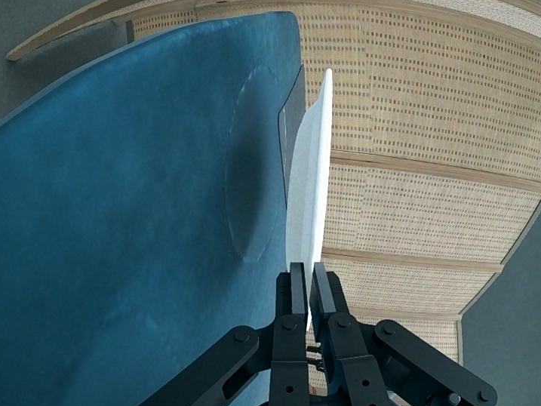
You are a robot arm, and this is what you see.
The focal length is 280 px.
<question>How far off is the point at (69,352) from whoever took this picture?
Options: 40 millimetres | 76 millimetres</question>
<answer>76 millimetres</answer>
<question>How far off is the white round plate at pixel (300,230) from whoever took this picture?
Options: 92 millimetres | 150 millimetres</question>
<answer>150 millimetres</answer>
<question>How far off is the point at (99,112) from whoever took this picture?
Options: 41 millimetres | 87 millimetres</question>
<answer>87 millimetres</answer>
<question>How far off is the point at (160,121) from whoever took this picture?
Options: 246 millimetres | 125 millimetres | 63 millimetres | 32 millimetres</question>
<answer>125 millimetres</answer>
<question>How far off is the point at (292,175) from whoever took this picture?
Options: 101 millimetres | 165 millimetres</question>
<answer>165 millimetres</answer>
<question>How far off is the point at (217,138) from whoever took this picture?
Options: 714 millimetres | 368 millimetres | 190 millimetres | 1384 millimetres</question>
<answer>190 millimetres</answer>
